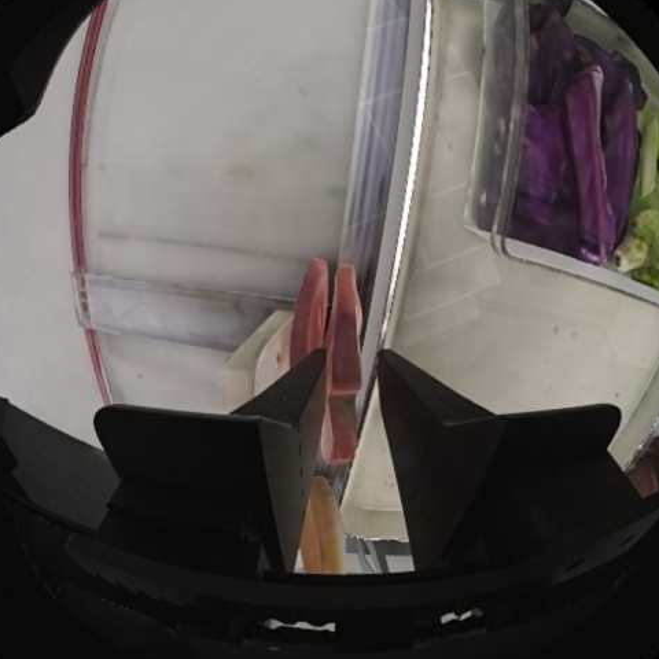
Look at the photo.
From where the picture was taken, the clear plastic holder at pixel (164, 310) is about sixteen centimetres away.
The vector from the cabbage leaf at pixel (626, 142) to the lettuce leaf at pixel (640, 242) has a length of five centimetres.
The z-distance from the camera to the lettuce leaf at pixel (640, 242) is eleven centimetres.
